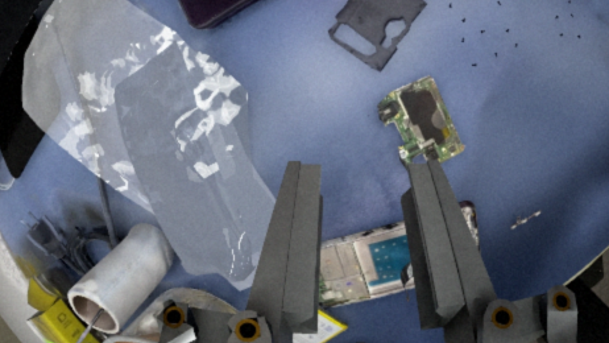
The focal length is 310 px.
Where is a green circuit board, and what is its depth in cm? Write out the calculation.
Position in the image: (415, 114)
Opposite edges: (400, 135), (448, 112)
Apparent span = √((448 - 400)² + (135 - 112)²) = 53 px
True span ≈ 3.9 cm
Distance = focal length · true span / apparent span = 310 · 3.9 / 53 = 22.8 cm
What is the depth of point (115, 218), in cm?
24.1
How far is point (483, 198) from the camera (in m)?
0.23
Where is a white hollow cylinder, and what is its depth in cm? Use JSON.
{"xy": [146, 251], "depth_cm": 20.6}
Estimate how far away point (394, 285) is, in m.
0.24
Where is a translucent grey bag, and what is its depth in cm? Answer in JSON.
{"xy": [168, 180], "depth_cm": 18.6}
